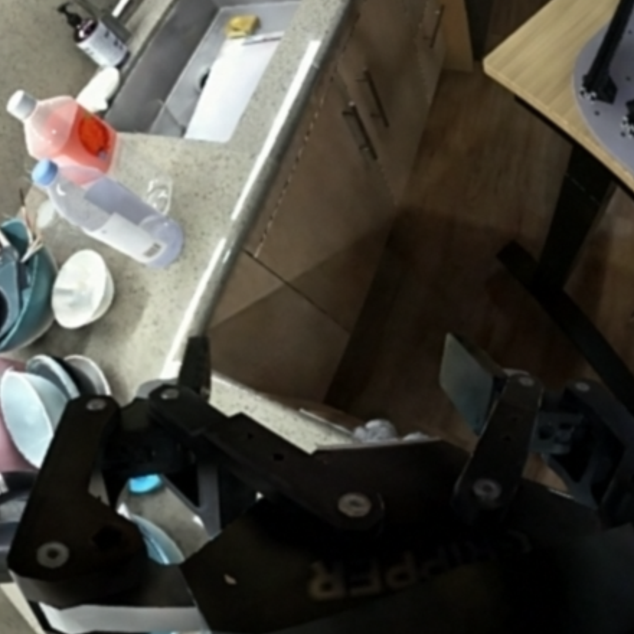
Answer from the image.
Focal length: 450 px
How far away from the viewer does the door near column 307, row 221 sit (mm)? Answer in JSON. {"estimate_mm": 863}
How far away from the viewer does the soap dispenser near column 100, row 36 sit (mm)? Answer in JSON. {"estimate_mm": 765}
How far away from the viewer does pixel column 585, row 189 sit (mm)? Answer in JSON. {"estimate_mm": 607}
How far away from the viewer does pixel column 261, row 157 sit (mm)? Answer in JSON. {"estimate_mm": 644}
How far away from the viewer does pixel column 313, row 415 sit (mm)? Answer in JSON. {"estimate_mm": 601}
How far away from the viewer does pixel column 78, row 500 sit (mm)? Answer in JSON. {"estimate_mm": 69}
